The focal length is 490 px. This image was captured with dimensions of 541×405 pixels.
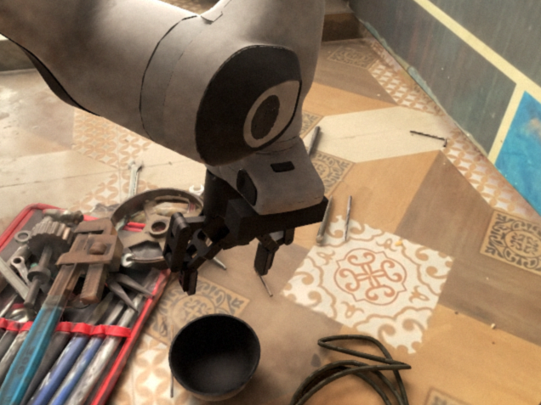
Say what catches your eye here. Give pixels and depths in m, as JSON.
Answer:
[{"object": "pipe wrench", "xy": [90, 242], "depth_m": 0.656}, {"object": "coiled cord", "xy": [401, 398], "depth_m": 0.535}, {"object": "gear", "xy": [48, 249], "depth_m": 0.661}, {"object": "black bowl", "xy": [209, 374], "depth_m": 0.562}]

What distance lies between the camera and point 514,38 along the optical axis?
68.4 cm

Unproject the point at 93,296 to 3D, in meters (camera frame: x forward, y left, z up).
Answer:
(0.603, 0.220, -0.117)

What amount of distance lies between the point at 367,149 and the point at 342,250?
0.875ft

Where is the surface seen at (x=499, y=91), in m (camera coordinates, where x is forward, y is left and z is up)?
(0.731, -0.344, 0.167)

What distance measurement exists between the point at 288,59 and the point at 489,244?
1.718 feet

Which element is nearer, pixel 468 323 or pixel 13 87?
pixel 468 323

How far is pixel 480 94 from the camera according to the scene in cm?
77.8

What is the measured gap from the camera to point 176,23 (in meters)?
0.316

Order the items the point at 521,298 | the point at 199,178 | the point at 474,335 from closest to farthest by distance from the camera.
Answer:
the point at 474,335 < the point at 521,298 < the point at 199,178

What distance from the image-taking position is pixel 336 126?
96.3 centimetres

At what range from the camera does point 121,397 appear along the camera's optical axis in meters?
0.545

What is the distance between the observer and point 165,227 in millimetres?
713

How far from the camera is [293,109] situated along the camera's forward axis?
370 mm

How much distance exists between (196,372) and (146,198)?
30.4 centimetres

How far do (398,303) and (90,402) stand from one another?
0.393 metres

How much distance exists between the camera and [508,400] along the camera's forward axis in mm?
548

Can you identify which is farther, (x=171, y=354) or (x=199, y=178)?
(x=199, y=178)
